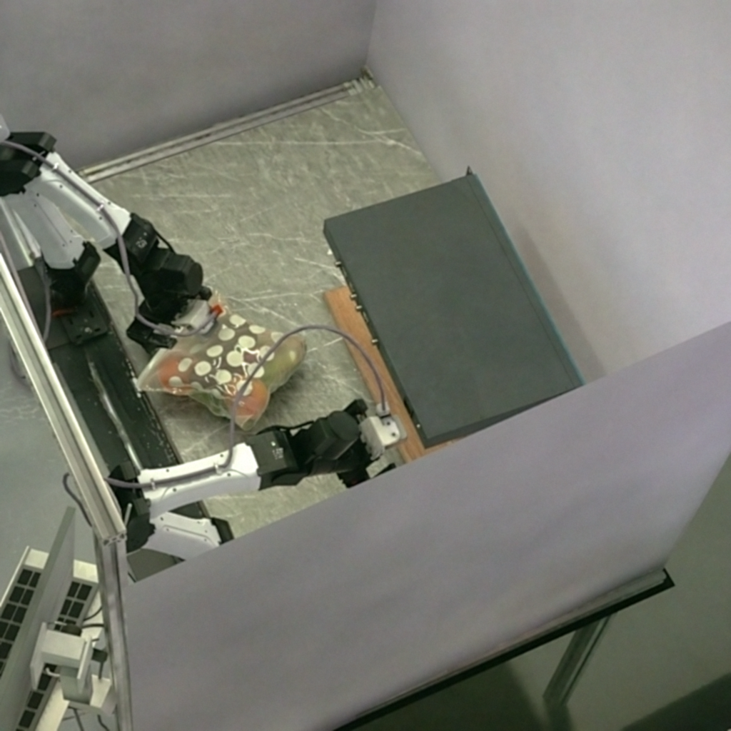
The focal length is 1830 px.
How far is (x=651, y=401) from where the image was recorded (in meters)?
2.504

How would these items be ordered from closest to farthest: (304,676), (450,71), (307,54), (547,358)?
1. (304,676)
2. (547,358)
3. (450,71)
4. (307,54)

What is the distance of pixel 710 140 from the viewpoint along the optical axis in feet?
8.526

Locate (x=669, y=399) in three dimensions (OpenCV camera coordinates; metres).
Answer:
(0.423, 0.047, 2.535)

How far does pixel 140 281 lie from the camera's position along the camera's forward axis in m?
3.145

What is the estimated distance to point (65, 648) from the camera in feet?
7.672

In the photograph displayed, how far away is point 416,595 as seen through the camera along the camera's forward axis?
2.684m

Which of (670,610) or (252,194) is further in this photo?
(670,610)

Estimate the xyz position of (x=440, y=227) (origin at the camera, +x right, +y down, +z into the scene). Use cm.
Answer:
(12.7, -23.6, 311.4)

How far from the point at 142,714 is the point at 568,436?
27.50 inches

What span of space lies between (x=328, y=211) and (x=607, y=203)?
0.716m

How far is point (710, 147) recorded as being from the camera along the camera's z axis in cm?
260.5

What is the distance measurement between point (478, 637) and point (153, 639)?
2.845ft

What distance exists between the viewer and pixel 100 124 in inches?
136.35

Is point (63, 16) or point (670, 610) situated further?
point (670, 610)

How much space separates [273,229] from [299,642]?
1.093m

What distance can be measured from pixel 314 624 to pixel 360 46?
147.7 cm

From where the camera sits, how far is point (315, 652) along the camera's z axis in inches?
105.15

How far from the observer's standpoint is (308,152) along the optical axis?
356.9 centimetres

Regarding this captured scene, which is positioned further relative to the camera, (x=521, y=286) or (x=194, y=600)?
(x=521, y=286)

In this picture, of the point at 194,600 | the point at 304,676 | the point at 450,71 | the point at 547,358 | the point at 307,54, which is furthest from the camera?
the point at 307,54

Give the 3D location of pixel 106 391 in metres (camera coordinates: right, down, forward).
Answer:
(-0.461, 0.046, 3.255)

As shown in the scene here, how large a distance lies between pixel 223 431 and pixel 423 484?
38.00 inches
